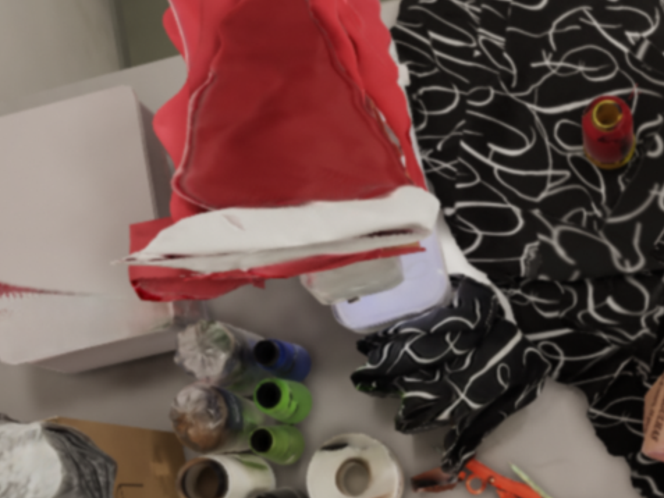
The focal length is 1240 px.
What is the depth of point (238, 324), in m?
1.465
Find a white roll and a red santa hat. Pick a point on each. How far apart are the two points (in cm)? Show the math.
White roll: pixel (370, 476), depth ≈ 135.5 cm
Red santa hat: pixel (279, 159), depth ≈ 115.8 cm
Difference across the image ≈ 34.2 cm
Depth difference = 135.5 − 115.8 = 19.7 cm
Straight-line distance = √(difference across the image² + depth difference²) = √(34.2² + 19.7²) = 39.5 cm
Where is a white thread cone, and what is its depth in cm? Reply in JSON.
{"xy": [227, 486], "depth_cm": 125.7}
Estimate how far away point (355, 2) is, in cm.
128.2
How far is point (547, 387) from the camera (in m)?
1.391
